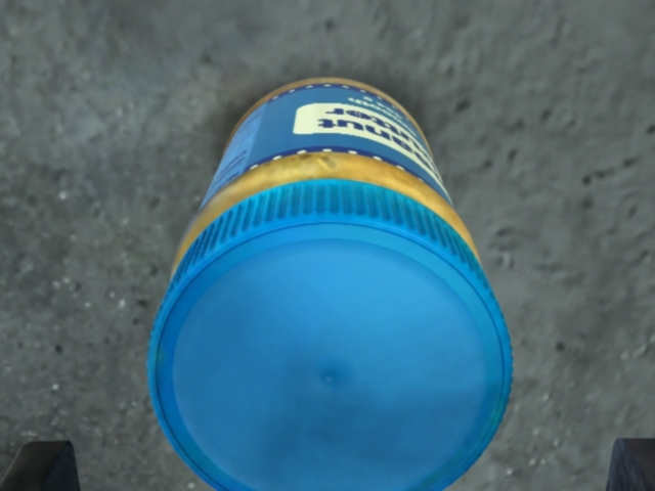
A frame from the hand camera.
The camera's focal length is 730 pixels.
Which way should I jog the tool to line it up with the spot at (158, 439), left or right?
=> Left
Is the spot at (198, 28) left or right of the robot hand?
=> Left
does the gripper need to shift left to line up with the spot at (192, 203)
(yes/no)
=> Yes
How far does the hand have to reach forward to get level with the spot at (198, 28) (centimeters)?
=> 13.9 centimeters
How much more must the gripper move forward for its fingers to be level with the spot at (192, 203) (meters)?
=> 0.141 meters
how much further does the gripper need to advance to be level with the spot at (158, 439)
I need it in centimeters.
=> 14.2 centimeters
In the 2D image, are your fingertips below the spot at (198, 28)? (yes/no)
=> Yes
